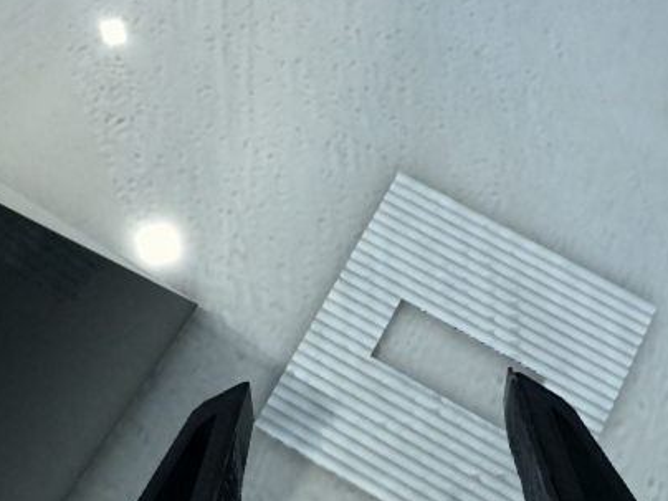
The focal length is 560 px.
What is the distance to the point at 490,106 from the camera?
10.30 inches

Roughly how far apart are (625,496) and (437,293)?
167 millimetres

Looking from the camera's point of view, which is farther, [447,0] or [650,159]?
[447,0]

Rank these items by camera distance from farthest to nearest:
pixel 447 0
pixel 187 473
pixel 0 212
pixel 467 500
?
pixel 447 0 → pixel 467 500 → pixel 0 212 → pixel 187 473

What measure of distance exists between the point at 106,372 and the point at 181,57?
154 mm

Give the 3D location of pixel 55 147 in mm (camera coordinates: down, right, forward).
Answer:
(-46, -126, 265)

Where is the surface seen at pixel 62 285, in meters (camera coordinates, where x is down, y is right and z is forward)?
(0.009, -0.068, 0.144)

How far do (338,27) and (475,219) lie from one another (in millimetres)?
114

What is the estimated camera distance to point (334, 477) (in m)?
0.226

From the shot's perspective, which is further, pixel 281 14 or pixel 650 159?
pixel 281 14

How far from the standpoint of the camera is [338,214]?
25.2 cm

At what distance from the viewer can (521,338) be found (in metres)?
0.232

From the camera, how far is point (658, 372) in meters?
0.230

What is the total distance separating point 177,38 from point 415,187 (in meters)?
0.135

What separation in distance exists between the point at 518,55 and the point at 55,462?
0.844 feet

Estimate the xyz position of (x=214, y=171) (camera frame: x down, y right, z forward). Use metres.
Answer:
(-0.036, -0.054, 0.260)

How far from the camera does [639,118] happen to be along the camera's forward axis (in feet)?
0.844

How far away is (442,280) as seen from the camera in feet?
0.787

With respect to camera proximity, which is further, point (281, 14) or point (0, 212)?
point (281, 14)

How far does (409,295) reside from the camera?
23.8cm

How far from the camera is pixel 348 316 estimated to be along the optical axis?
237mm

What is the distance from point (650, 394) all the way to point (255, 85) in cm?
22.2

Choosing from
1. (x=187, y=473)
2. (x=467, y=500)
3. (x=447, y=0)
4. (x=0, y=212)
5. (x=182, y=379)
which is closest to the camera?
(x=187, y=473)
